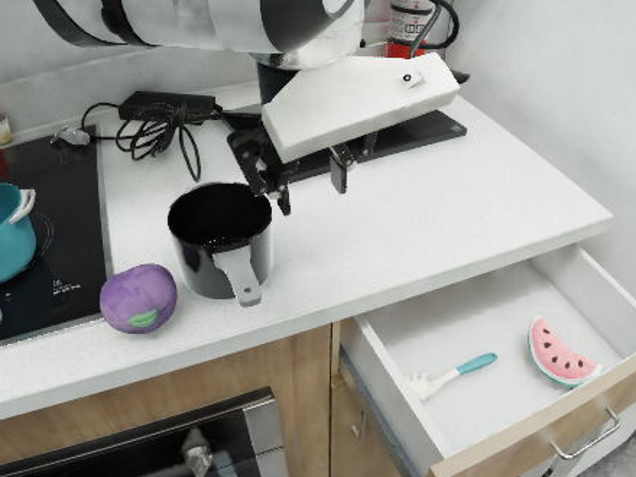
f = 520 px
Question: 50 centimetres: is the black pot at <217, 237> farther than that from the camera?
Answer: yes

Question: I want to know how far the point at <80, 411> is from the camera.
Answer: The depth is 52.9 centimetres.

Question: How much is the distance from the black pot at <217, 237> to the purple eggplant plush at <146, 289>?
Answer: Straight line: 15.7 centimetres.

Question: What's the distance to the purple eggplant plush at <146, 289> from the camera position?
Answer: Depth: 49.0 centimetres.

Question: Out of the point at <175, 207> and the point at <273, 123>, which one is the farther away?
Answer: The point at <175, 207> lies farther out.

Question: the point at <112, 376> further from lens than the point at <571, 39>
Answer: no

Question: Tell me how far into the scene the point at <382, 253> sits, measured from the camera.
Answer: Maybe 62.1 centimetres.

